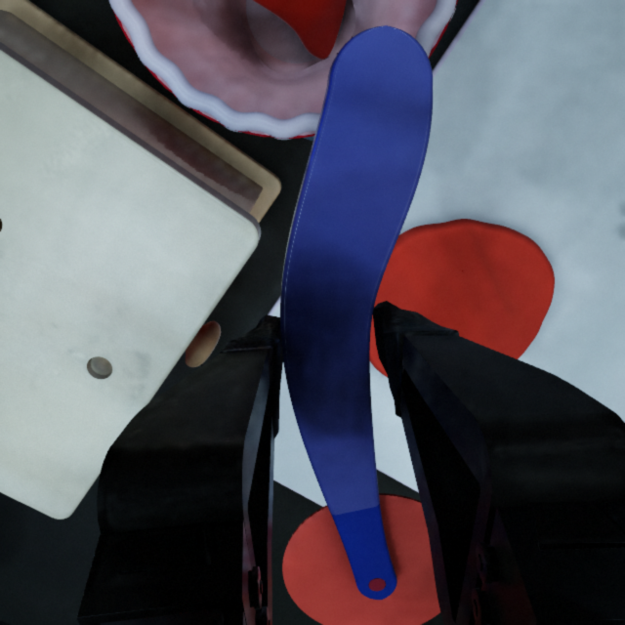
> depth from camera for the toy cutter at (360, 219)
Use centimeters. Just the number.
12.5
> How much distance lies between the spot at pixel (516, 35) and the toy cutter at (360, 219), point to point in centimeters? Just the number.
18.0
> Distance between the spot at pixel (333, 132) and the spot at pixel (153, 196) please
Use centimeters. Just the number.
7.6
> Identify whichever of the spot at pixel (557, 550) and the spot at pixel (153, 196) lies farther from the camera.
spot at pixel (153, 196)
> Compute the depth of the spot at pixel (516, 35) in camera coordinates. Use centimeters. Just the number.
24.6
